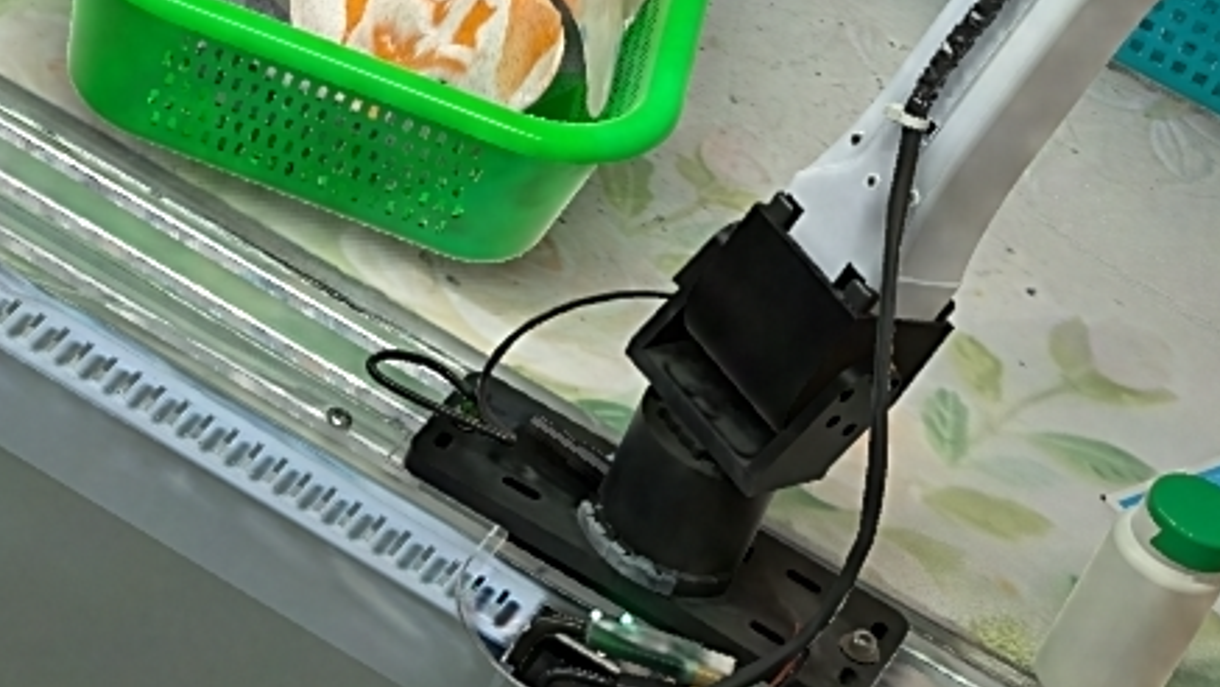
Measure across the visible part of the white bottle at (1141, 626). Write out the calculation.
Physical span ≈ 4.9 cm
Opposite edges: (1074, 586), (1185, 653)
Apparent span = √((1185 − 1074)² + (653 − 586)²) = 130 px
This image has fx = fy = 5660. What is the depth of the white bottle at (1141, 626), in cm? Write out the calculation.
Distance from the camera = focal length × physical span ÷ apparent span = 5660 × 4.9 ÷ 130 = 213.3 cm
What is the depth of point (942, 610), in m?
2.23
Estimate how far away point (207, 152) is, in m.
2.29
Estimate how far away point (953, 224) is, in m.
2.09
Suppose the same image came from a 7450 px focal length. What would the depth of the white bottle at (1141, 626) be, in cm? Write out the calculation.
Distance from the camera = focal length × physical span ÷ apparent span = 7450 × 4.9 ÷ 130 = 280.8 cm
